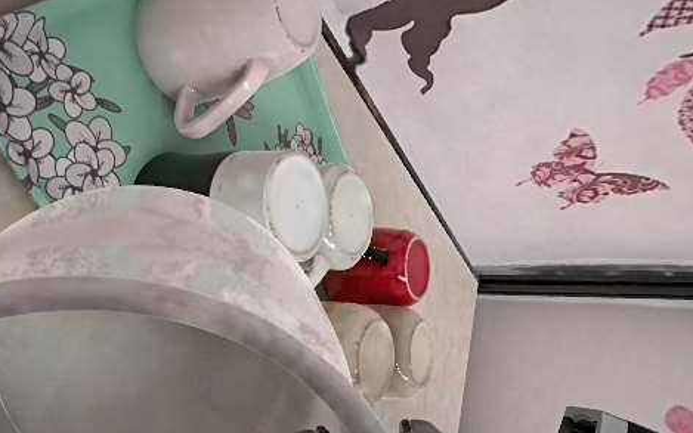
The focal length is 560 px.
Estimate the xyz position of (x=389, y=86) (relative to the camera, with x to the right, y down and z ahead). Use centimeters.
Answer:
(5.0, -15.6, 70.6)

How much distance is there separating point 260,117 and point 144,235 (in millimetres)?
407

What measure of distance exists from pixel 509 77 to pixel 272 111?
31.2cm

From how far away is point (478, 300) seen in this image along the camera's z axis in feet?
3.56

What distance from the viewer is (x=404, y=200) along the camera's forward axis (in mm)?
742

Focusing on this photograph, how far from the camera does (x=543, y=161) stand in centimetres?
79.2

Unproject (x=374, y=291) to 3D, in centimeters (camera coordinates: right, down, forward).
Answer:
(2.5, 7.4, 52.9)

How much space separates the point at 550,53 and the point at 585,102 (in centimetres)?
9.0

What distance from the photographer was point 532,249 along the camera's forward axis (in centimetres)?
100.2

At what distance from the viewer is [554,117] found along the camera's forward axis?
71.4 cm

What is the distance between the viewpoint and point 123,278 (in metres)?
0.06

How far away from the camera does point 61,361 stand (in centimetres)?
13.5

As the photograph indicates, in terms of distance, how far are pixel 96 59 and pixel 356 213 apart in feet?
0.71

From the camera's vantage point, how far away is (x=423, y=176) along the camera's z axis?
868 mm
